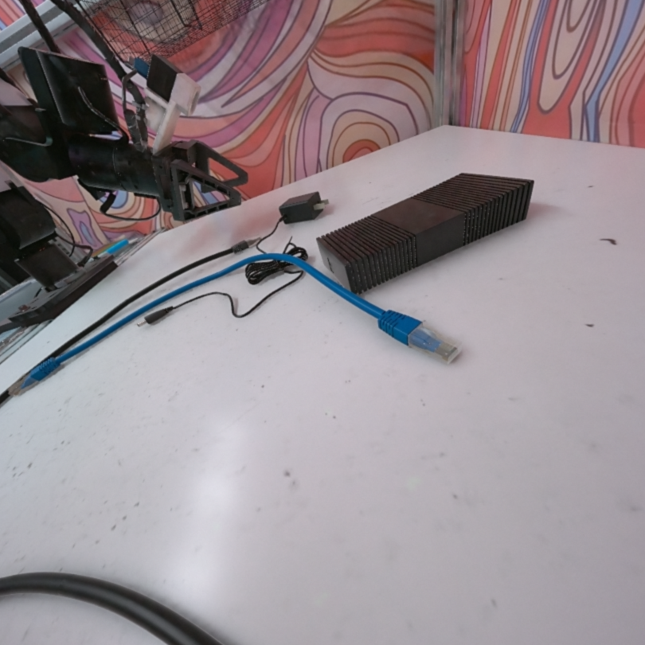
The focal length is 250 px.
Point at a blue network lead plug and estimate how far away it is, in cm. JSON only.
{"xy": [400, 325], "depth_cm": 13.5}
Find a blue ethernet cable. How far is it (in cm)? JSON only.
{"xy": [362, 305], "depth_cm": 15.4}
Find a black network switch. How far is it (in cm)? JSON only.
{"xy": [374, 236], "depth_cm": 18.5}
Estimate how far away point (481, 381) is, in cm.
11.1
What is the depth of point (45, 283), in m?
0.433
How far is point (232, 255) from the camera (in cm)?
34.1
